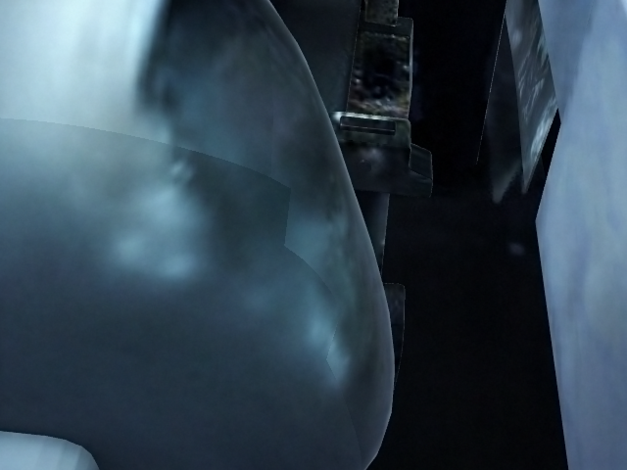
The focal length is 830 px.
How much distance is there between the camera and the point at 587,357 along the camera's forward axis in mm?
290

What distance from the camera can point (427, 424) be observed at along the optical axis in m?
1.10

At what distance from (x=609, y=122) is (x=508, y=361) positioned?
940 millimetres

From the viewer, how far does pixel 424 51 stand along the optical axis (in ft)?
4.01

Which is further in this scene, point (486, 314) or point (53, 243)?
point (486, 314)

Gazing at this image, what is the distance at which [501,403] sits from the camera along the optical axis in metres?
1.13

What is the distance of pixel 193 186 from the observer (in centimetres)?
13.7

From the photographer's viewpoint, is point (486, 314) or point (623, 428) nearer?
point (623, 428)

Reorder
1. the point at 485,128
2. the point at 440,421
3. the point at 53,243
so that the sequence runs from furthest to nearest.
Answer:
the point at 485,128, the point at 440,421, the point at 53,243

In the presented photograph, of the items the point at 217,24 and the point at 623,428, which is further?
the point at 623,428

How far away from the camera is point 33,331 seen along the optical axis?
0.483 feet

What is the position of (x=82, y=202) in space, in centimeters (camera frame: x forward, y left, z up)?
(13.2, 3.7, 0.5)

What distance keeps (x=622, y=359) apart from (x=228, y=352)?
5.82 inches

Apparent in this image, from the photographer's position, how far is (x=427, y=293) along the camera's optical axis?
127.1cm

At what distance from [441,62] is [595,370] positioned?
1.00 meters

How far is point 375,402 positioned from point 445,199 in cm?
126.1

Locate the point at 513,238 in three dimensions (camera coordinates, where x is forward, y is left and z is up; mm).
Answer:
(1356, -329, -6)

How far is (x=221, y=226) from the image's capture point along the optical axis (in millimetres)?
140

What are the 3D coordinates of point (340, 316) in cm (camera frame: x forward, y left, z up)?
(16.1, -0.5, -1.6)

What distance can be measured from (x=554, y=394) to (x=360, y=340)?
40.97 inches

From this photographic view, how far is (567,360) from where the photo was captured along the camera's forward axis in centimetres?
31.7

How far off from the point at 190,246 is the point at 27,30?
43mm

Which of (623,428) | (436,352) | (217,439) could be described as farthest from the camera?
(436,352)
